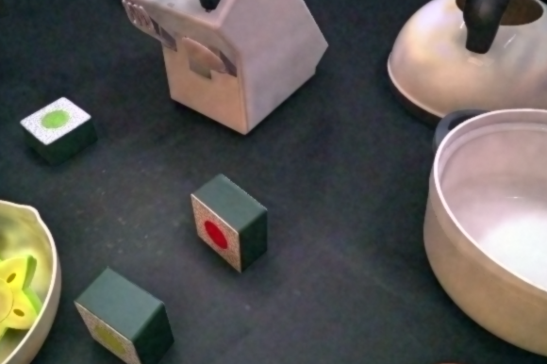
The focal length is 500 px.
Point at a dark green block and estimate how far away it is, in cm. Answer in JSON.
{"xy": [144, 345], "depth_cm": 21.8}
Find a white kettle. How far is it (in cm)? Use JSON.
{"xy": [487, 56], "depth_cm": 31.2}
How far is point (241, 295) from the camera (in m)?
0.262
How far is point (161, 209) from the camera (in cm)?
30.8
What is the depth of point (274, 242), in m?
0.285
